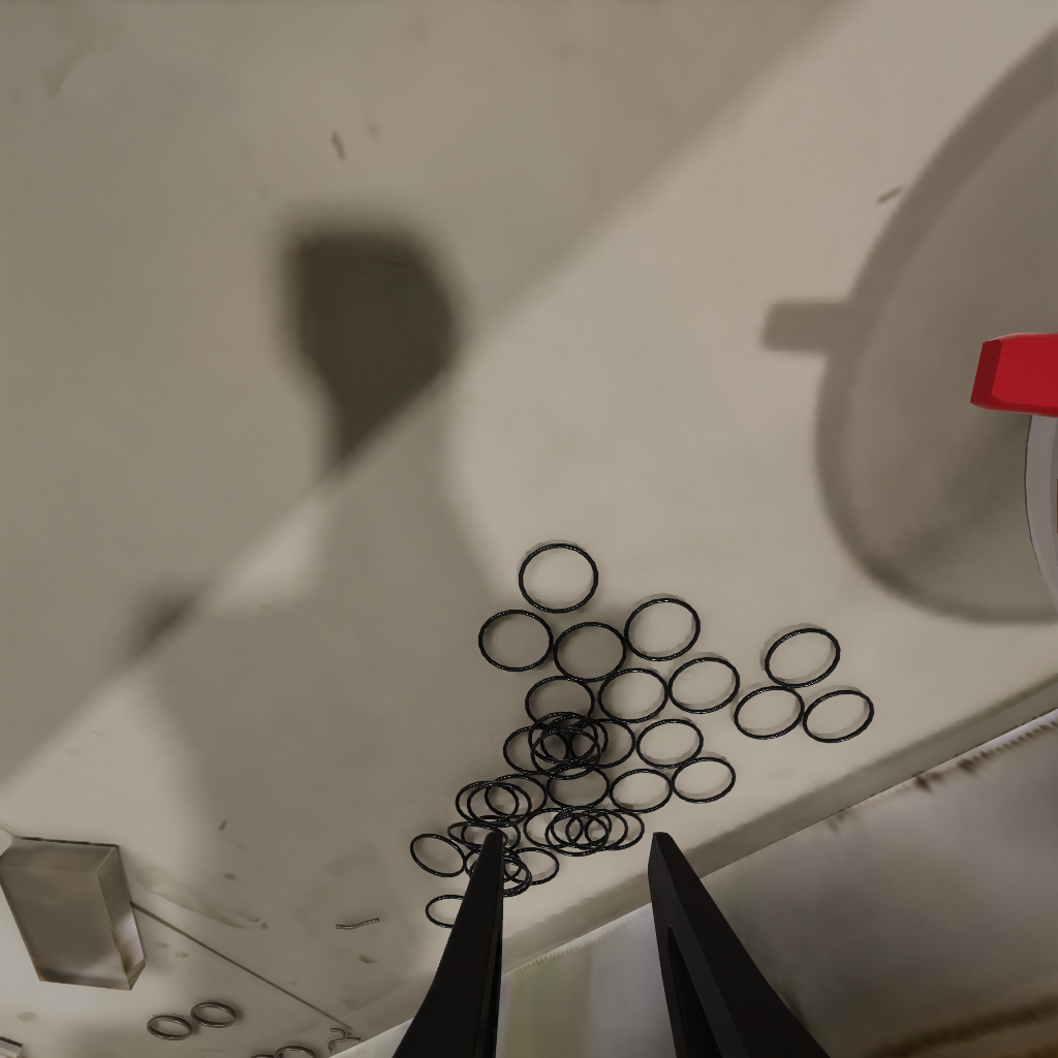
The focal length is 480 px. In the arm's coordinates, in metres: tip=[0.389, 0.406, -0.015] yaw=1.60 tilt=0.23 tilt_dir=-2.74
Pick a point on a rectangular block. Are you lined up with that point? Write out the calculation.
Rectangular block: pixel (38, 885)
Going straight down, the gripper lands at: (575, 743)
Gap right in the picture ≈ -0.167 m
Gap up in the picture ≈ -0.052 m
Picture right, in the arm's axes = (cos(yaw), sin(yaw)) = (cos(1.60), sin(1.60)) = (-0.029, 1.000)
Picture up, in the arm's axes = (-sin(yaw), cos(yaw)) = (-1.000, -0.029)
Move = gap right · picture right + gap up · picture up = -0.167 · (-0.029, 1.000) + (-0.052) · (-1.000, -0.029) = (0.057, -0.165) m
New position = tip + move = (0.389, 0.406) + (0.057, -0.165) = (0.446, 0.241) m
Distance to move = √(0.057² + (-0.165)²) = 0.175 m
Lined up (within 0.02 m)? 0.175 ≥ 0.02, so no
